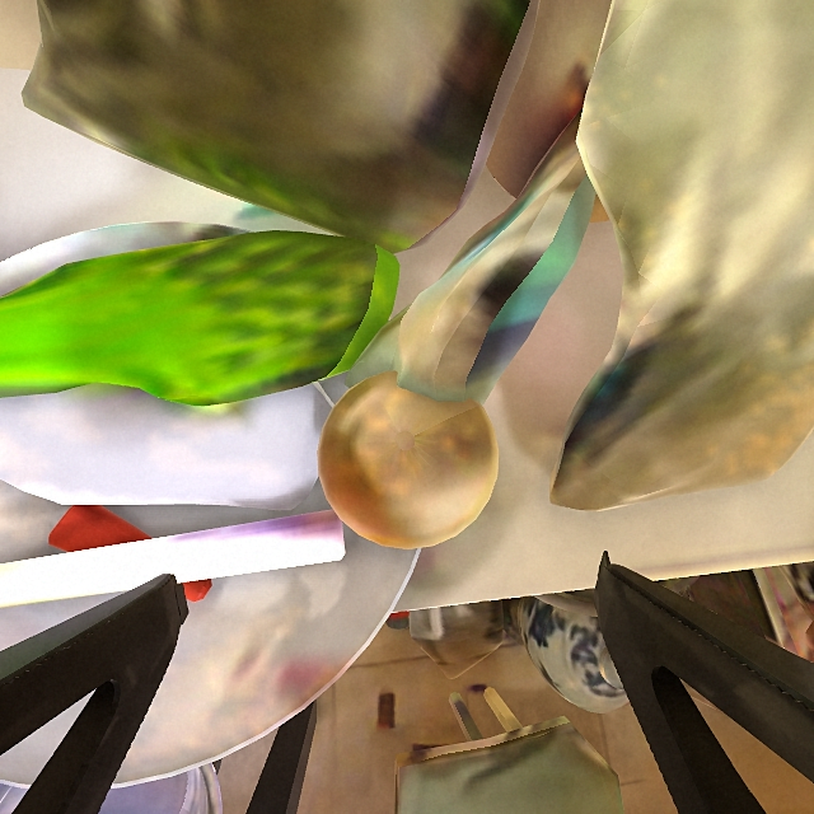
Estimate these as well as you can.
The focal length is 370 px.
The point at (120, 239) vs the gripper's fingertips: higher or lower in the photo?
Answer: The point at (120, 239) is higher in the photo.
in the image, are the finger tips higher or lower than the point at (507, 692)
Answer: In the image, the finger tips appear higher than the point at (507, 692).
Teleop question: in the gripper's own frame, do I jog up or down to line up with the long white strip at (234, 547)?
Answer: To aim directly at the long white strip at (234, 547), the end effector must shift, in its own frame, down.
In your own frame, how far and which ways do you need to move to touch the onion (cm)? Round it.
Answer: You'd move 1 cm to the left, 2 cm up and 3 cm forward.
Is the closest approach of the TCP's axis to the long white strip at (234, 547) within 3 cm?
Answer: no
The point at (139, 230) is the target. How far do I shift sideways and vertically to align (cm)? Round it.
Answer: Move the gripper 10 cm to the left and 9 cm up.
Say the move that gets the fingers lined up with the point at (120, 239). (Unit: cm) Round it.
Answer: The offset is 11 cm to the left and 8 cm up.
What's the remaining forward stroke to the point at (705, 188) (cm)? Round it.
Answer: The point at (705, 188): 3 cm.
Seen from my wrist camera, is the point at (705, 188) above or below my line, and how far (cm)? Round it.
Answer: A correction of 9 cm up.
